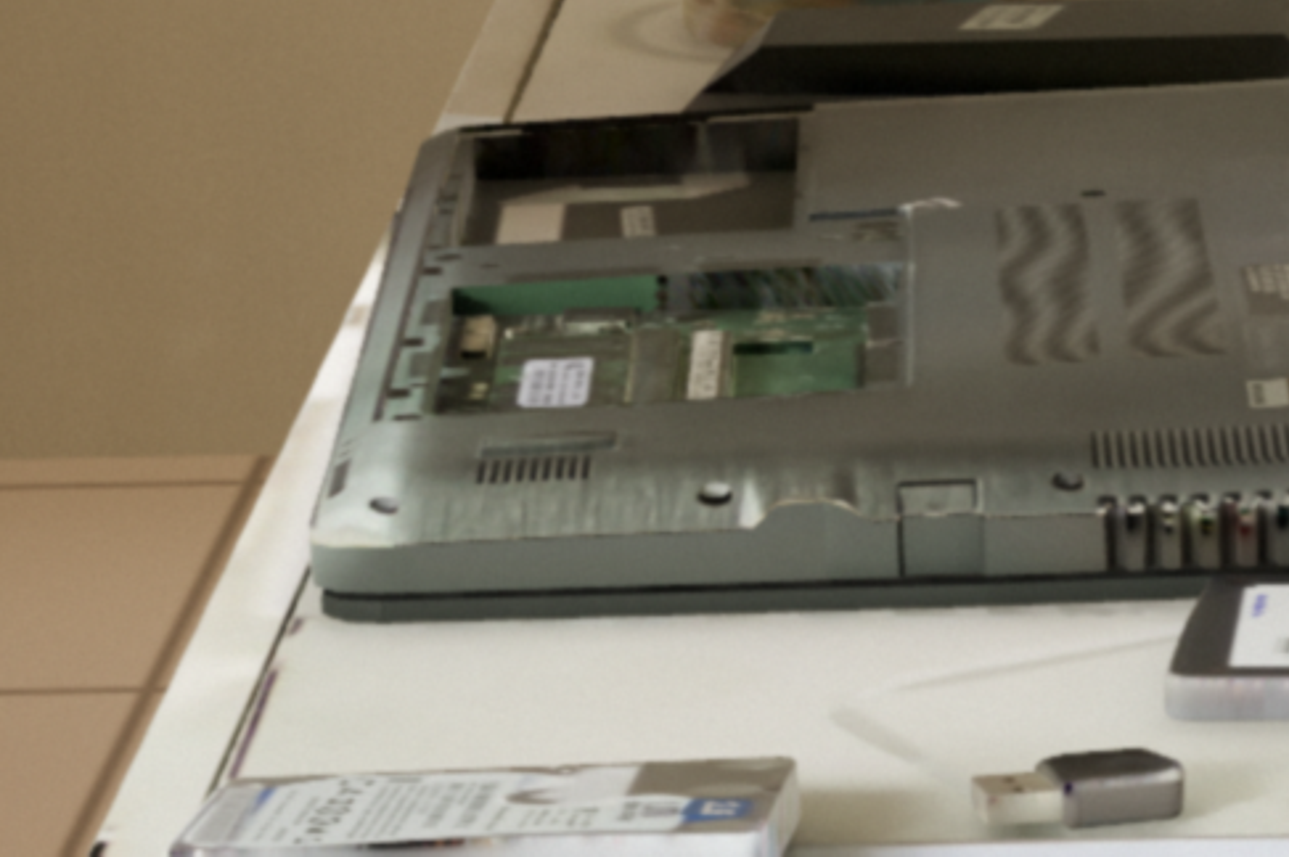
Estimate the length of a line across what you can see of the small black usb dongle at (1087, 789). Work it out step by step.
Physical size ≈ 3.6 cm
Opposite edges: (971, 801), (1185, 780)
Apparent size = sqrt((1185 - 971)^2 + (801 - 780)^2) = 215 px
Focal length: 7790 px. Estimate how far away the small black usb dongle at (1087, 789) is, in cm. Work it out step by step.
Depth = focal length * physical size / apparent size = 7790 * 3.6 / 215 = 130.4 cm
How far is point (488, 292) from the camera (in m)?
1.624
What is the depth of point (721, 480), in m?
1.452
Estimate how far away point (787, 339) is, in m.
1.586
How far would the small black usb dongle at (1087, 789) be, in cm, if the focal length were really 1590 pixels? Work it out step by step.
Depth = focal length * physical size / apparent size = 1590 * 3.6 / 215 = 26.6 cm
